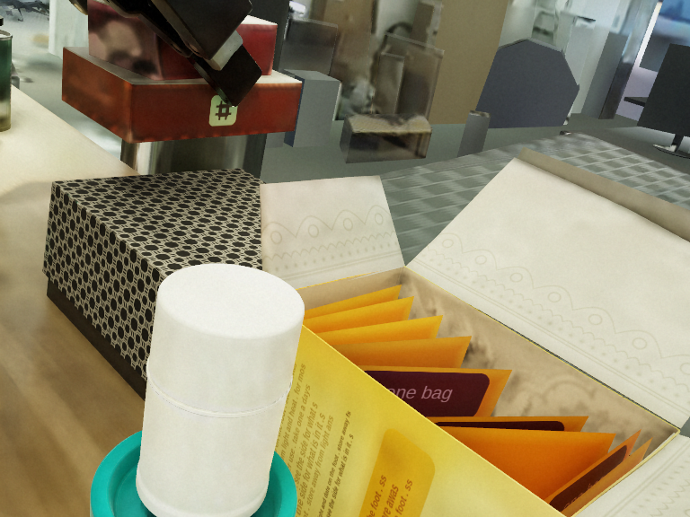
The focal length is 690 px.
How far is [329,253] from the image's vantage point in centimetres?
24.1

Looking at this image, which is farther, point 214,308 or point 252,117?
point 252,117

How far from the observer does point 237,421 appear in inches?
5.86

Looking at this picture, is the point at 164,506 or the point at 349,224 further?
the point at 349,224

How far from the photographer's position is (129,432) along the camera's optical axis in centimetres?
26.7

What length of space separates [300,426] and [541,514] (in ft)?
0.27

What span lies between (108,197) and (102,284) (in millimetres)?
44

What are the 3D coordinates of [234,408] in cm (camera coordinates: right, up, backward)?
(-2.3, -3.2, -14.7)

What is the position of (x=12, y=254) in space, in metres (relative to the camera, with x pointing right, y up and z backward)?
(-0.179, 0.002, -0.373)

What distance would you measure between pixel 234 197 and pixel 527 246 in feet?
0.51

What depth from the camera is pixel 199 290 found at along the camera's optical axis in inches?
5.91

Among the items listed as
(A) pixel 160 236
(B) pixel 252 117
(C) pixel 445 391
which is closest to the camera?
(C) pixel 445 391

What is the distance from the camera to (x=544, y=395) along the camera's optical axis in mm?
230

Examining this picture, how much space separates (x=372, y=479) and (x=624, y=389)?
0.08m

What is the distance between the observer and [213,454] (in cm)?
15.1

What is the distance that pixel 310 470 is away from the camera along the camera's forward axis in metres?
0.21

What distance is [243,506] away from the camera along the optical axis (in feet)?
0.54
